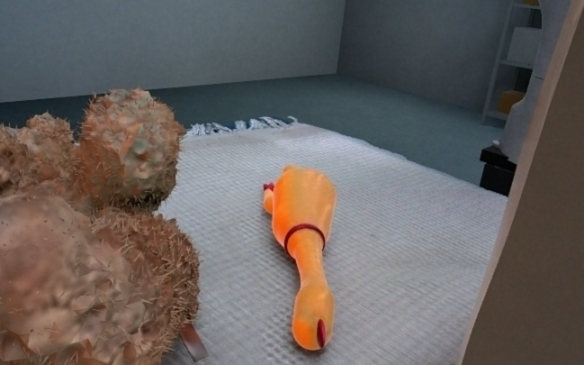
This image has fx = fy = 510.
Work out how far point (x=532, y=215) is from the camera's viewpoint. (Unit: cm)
21.2 centimeters

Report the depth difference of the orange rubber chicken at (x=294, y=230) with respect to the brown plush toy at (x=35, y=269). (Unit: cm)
30.5 centimeters

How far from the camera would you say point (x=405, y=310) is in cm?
45.6 centimeters

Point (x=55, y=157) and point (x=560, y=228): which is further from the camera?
Point (x=55, y=157)

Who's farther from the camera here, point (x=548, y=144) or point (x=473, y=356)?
Point (x=473, y=356)

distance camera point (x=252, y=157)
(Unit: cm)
79.4 centimeters

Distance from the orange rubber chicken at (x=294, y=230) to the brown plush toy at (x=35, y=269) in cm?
32.1 centimeters

